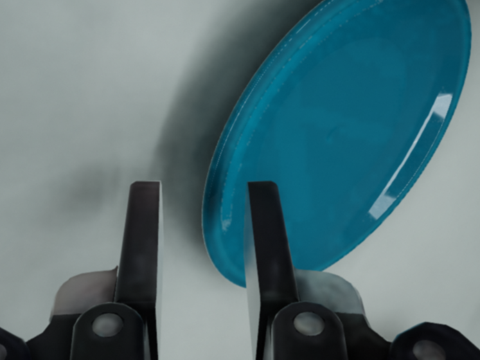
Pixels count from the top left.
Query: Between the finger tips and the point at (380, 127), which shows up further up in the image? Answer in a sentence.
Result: The point at (380, 127) is further up in the image.
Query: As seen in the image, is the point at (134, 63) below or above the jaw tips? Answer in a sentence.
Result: In the image, the point at (134, 63) is above the jaw tips.
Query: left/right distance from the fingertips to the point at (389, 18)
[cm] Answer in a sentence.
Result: Compared with the fingertips, the point at (389, 18) sits off to the side by 4.8 centimeters right.
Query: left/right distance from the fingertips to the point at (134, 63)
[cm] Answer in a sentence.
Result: Compared with the fingertips, the point at (134, 63) sits off to the side by 1.5 centimeters left.
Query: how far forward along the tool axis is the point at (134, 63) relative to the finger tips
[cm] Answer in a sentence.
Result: The remaining forward travel before the fingers are even with the point at (134, 63) is 1.4 centimeters.
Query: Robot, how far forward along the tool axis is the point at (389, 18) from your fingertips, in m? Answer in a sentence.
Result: The along-axis distance from the fingertips to the point at (389, 18) works out to 0.044 meters.
